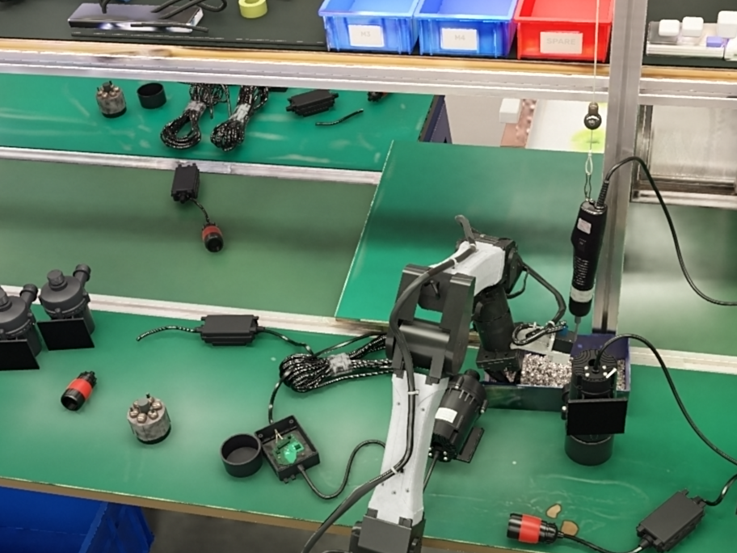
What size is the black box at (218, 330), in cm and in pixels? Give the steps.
Physical size ≈ 12.5 cm
Opposite edges: (193, 330), (264, 330)
Apparent size = 264 − 193 = 71 px
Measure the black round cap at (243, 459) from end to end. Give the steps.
Physical size ≈ 7.0 cm
Opposite edges: (235, 434), (249, 476)
Apparent size = √((249 − 235)² + (476 − 434)²) = 44 px
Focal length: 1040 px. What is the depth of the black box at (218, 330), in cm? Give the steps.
Depth = focal length × physical size / apparent size = 1040 × 12.5 / 71 = 183.1 cm
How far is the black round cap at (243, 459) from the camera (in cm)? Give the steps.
Depth = focal length × physical size / apparent size = 1040 × 7.0 / 44 = 165.5 cm
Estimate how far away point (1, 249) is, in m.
2.074
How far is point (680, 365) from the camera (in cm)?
170.0
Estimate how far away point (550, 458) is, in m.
1.584
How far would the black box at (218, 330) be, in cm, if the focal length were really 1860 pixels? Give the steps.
Depth = focal length × physical size / apparent size = 1860 × 12.5 / 71 = 327.5 cm
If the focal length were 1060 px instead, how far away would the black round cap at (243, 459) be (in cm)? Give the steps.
Depth = focal length × physical size / apparent size = 1060 × 7.0 / 44 = 168.6 cm
